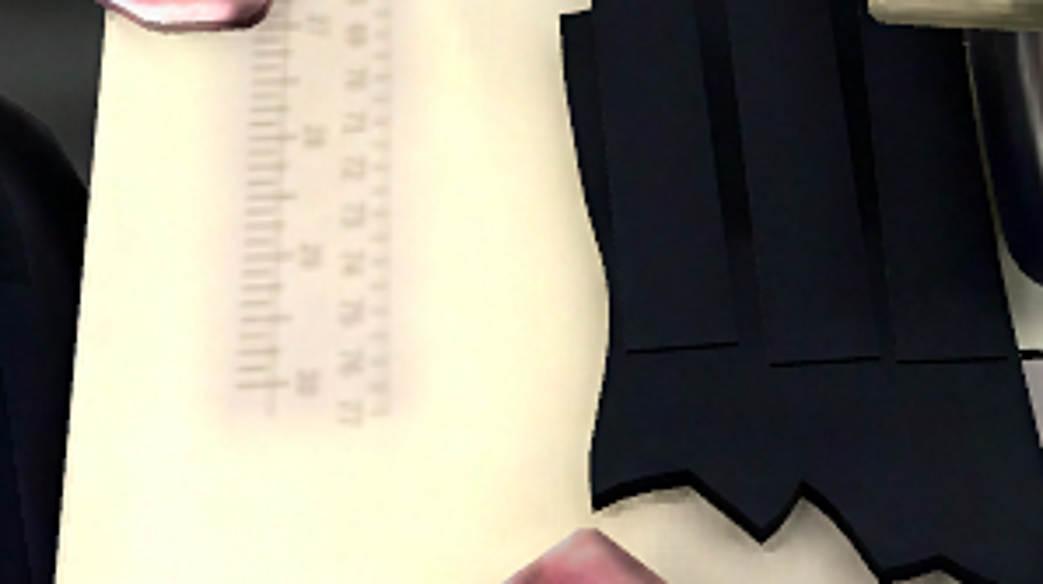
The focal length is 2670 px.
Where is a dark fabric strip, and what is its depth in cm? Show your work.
Pixel: (785, 113)
Endpoints: (745, 165), (850, 153)
Span in pixels = √((850 - 745)² + (165 - 153)²) = 106 px
Real span ≈ 1.7 cm
Distance from the camera = focal length · real span / span in pixels = 2670 · 1.7 / 106 = 42.8 cm
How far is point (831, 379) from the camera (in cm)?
40.5
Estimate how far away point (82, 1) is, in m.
1.504
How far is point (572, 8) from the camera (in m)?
0.455
